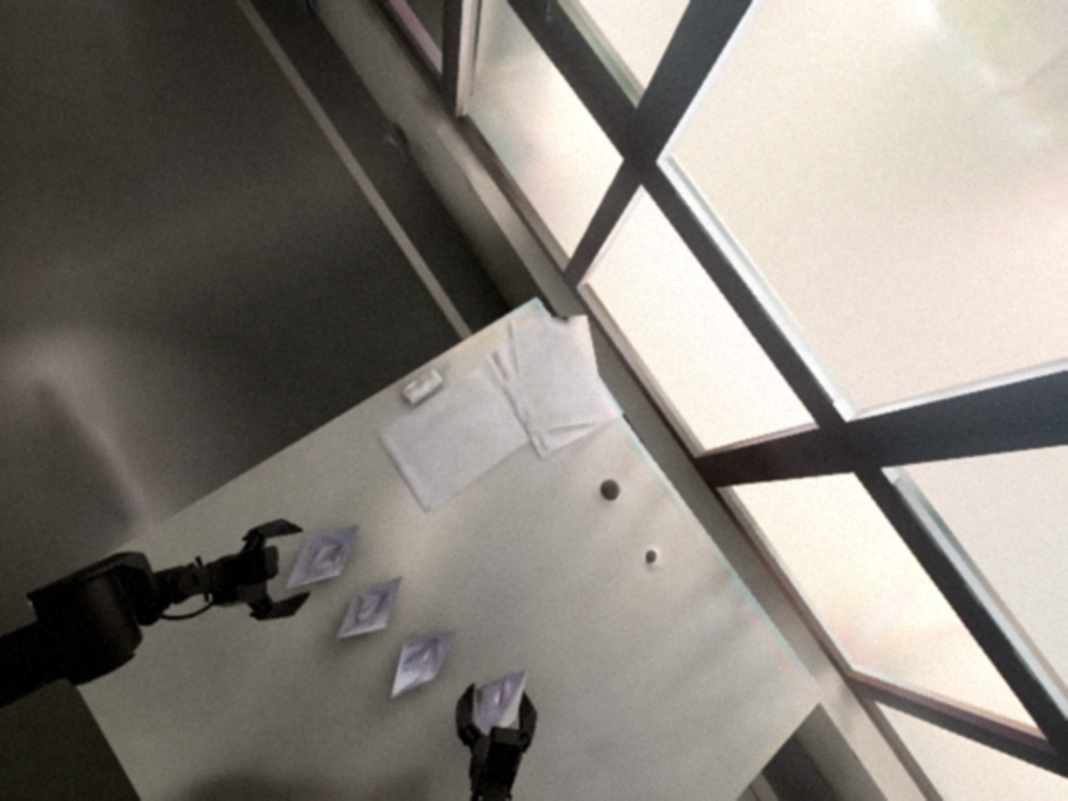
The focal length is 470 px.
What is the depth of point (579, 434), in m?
1.177
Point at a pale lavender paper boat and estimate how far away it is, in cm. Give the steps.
Pixel: (431, 649)
Endpoints: (400, 652), (438, 670)
Span in pixels = sqrt((438 - 400)^2 + (670 - 652)^2) = 42 px
Actual span: about 8.6 cm
Distance from the camera = focal length * actual span / span in pixels = 470 * 8.6 / 42 = 96.2 cm
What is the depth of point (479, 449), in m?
1.118
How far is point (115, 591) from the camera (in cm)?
59.2
